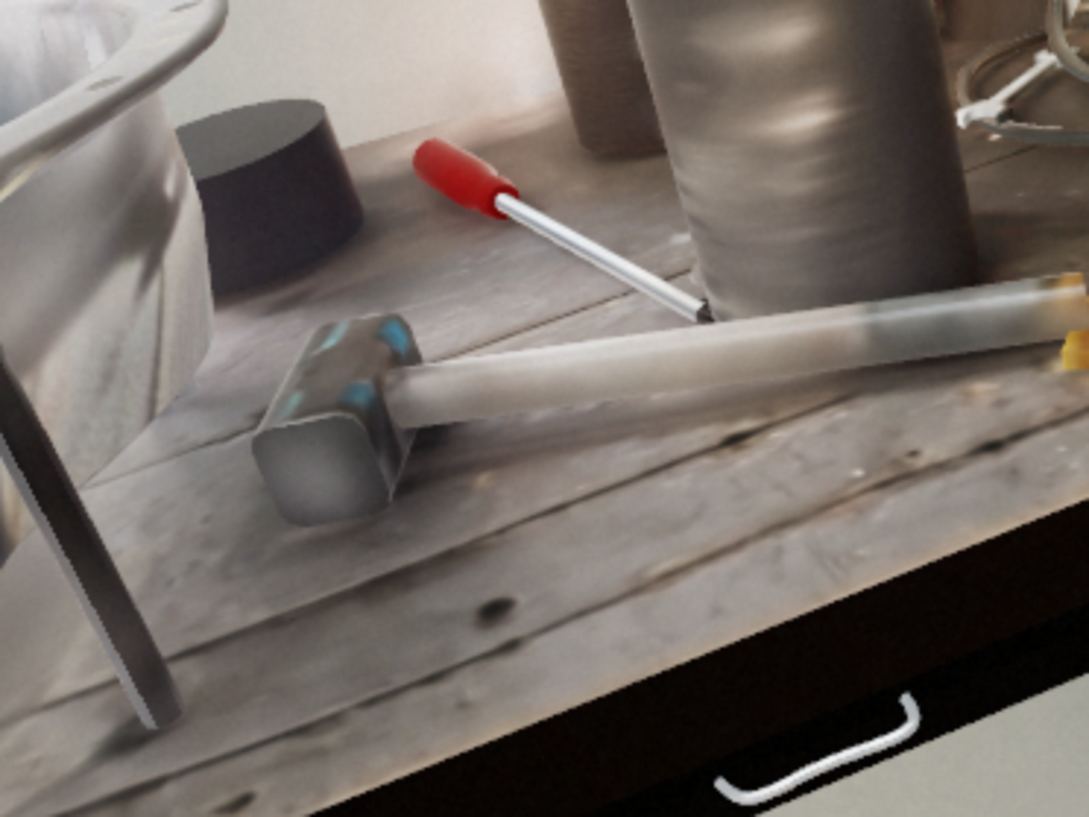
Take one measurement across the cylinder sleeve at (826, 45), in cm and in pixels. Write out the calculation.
True size ≈ 10.8 cm
Edge pixels: (647, 71), (939, 29)
Apparent size = √((939 − 647)² + (71 − 29)²) = 295 px
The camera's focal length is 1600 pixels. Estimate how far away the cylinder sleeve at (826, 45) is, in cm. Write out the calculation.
Depth = focal length × true size ÷ apparent size = 1600 × 10.8 ÷ 295 = 58.6 cm
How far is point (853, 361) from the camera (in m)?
0.57
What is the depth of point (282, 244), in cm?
80.0
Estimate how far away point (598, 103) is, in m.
0.84
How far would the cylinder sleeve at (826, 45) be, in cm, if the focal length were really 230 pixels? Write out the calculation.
Depth = focal length × true size ÷ apparent size = 230 × 10.8 ÷ 295 = 8.4 cm
